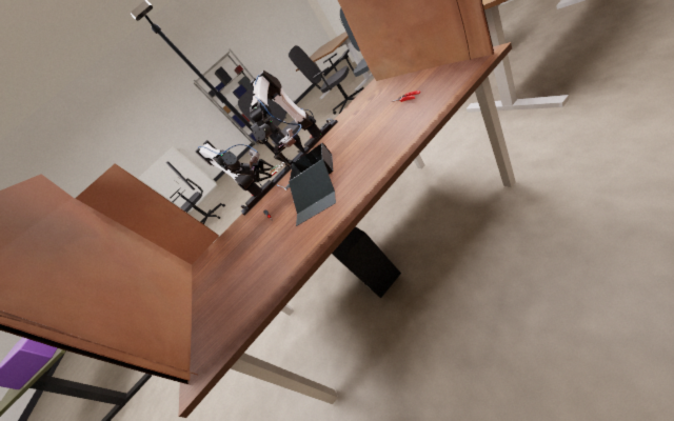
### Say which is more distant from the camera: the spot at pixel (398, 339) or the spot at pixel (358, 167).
the spot at pixel (398, 339)

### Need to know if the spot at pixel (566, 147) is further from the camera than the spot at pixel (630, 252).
yep

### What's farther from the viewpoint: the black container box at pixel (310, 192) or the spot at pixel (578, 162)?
the spot at pixel (578, 162)

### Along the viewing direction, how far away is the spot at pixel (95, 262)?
88.6 cm

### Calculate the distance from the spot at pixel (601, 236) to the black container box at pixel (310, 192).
121.7 cm

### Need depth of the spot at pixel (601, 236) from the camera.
102.4 cm

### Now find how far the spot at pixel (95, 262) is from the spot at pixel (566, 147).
222.9 cm

